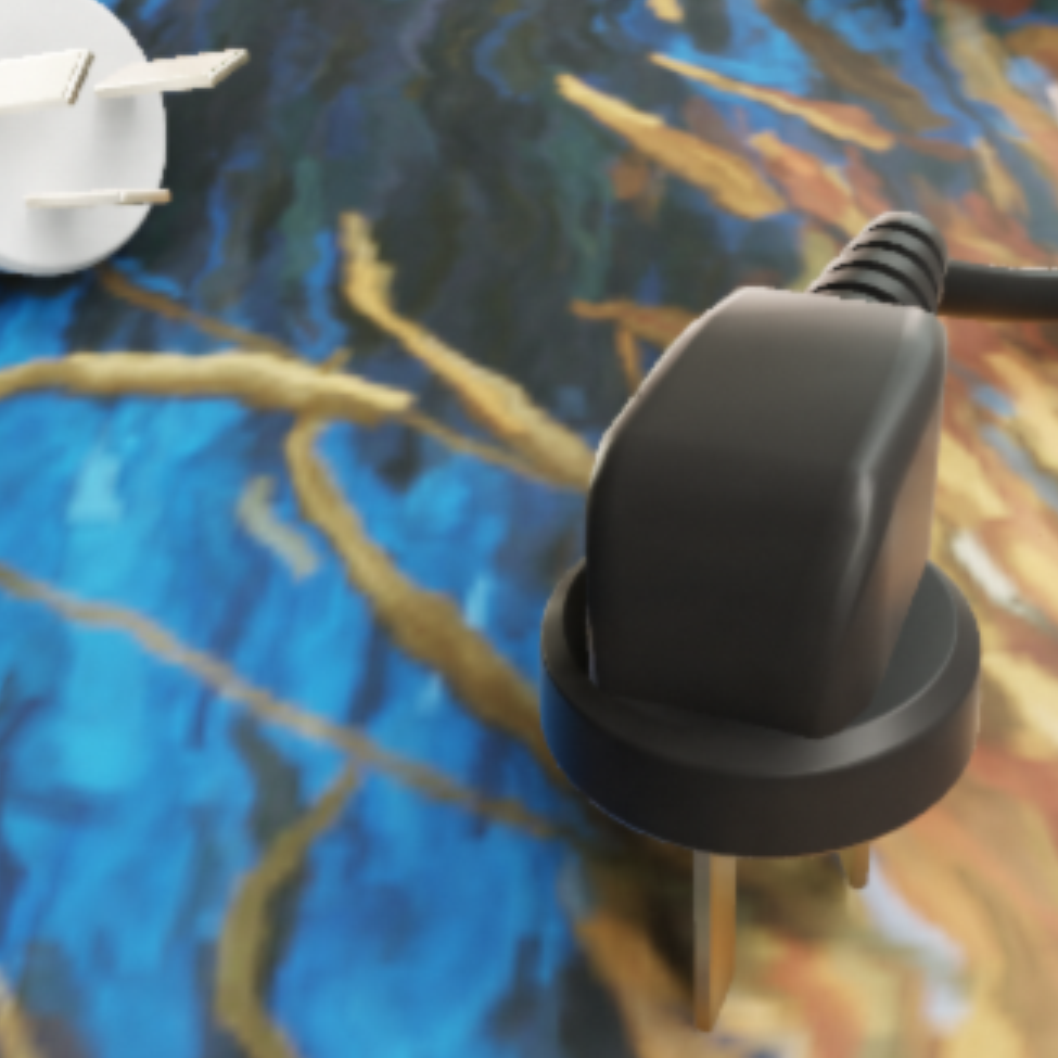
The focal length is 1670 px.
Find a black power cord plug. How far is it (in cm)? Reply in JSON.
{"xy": [734, 535], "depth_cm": 10.7}
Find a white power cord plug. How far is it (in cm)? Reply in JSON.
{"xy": [50, 180], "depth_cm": 18.5}
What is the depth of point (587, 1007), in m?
0.128
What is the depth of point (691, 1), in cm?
24.4
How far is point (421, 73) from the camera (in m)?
0.228
